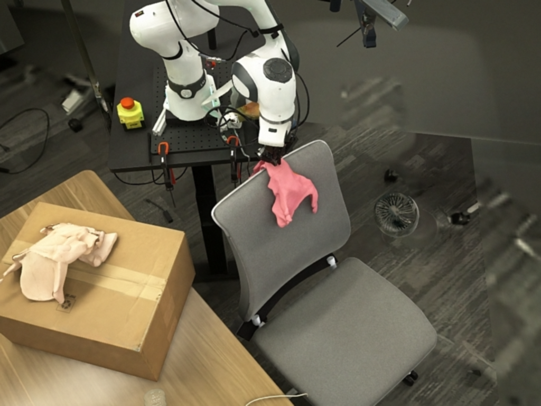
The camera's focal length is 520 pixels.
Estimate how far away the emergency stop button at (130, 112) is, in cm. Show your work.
Real span ≈ 11.2 cm
Endpoints: (127, 97), (134, 130)
Apparent span = √((134 - 127)² + (130 - 97)²) = 34 px
Distance from the camera = focal length × real span / apparent span = 520 × 11.2 / 34 = 171.3 cm
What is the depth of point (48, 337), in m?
1.376
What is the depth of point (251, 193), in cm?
145.4
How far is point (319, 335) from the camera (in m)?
1.723
